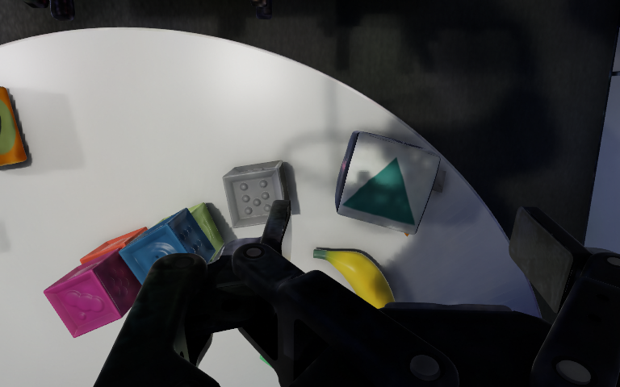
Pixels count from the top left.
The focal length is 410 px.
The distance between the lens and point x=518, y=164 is 46.2 in.
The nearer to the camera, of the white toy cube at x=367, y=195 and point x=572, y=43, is the white toy cube at x=367, y=195.
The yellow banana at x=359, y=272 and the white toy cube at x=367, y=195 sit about 4.2 in from each other.
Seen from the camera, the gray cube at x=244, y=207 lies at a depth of 16.0 in.
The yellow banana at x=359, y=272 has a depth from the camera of 17.1 in.
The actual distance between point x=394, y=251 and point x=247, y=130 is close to 8.4 in.
